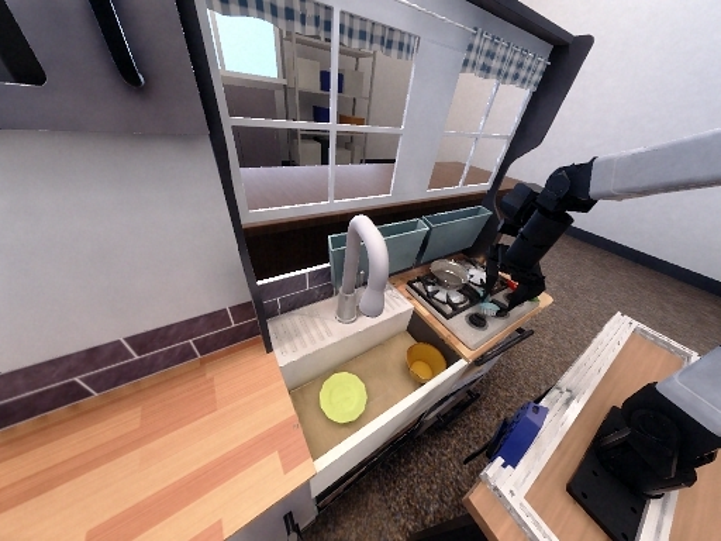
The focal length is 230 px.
what depth is the point at (594, 190) at
In inches, please. Answer in JSON.
=> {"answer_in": 12.1}
distance from camera to the orange bowl @ (421, 368)? In inches, please. Answer in JSON.
=> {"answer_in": 20.1}
Need the camera-distance difference: the oven door @ (444, 423) minus the faucet @ (369, 297). In inches, please. Answer in JSON.
=> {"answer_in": 15.6}
Depth reading at the yellow green plate @ (335, 395)? In inches, please. Answer in JSON.
=> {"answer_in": 17.7}
Of the silver metal pot @ (447, 274) and the point at (211, 414), is the latter farther from the camera? Answer in JSON.
=> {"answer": false}
What is the Euclidean distance between the oven door @ (444, 423) and the silver metal pot @ (447, 274)? In inches, please. Answer in JSON.
=> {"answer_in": 18.8}
Report the depth value at the point at (578, 379). In inches, please. Answer in JSON.
=> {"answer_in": 16.1}
Quick check: how far is the point at (594, 190) from the faucet @ (369, 297)? In inches, please. Answer in JSON.
=> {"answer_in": 13.4}
